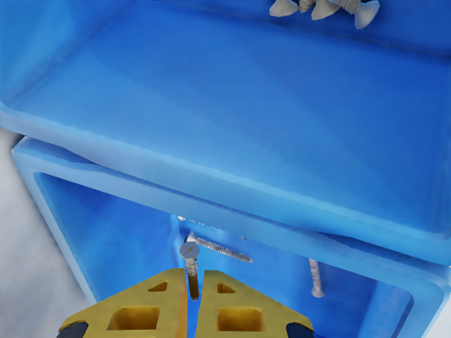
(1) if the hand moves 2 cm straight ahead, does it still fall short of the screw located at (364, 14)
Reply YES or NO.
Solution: NO
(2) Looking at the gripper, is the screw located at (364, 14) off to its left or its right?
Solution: right
